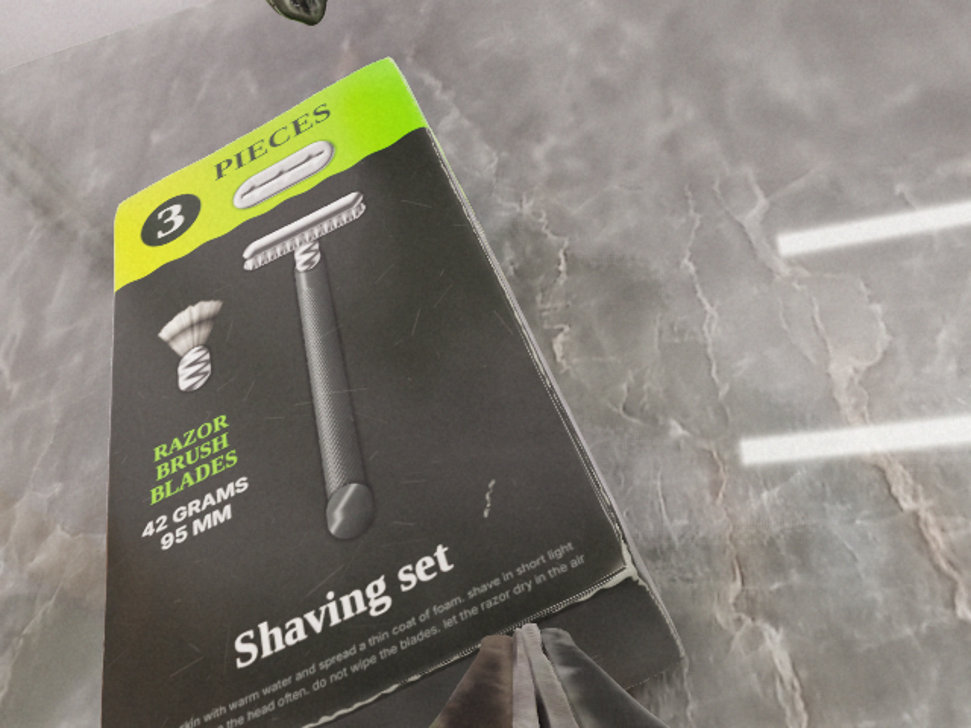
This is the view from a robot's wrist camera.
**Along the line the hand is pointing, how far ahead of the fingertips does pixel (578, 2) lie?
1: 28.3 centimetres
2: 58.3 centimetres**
1: 28.3 centimetres

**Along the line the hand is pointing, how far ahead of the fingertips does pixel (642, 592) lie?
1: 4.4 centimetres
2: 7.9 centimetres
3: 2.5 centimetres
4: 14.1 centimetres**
3: 2.5 centimetres

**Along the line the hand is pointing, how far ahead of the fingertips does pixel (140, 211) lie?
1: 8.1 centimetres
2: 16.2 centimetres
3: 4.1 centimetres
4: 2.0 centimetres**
2: 16.2 centimetres

